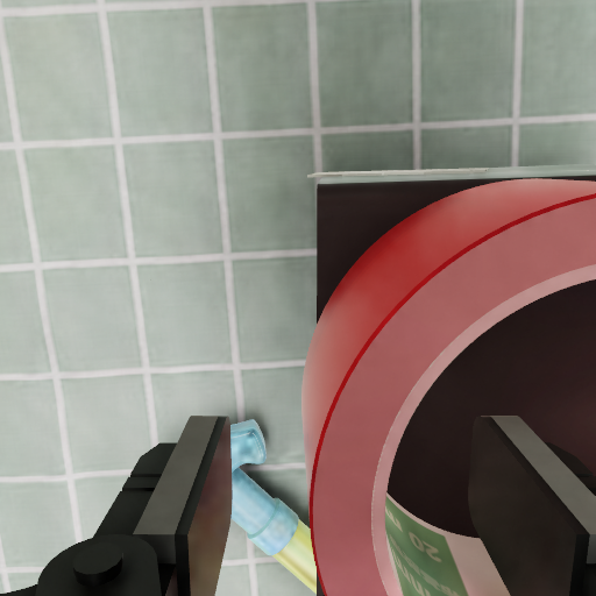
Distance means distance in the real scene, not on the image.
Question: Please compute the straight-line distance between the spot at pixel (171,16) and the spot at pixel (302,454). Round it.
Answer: 7 inches

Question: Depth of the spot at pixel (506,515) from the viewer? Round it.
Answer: 3 inches

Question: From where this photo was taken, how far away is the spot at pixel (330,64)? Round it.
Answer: 8 inches

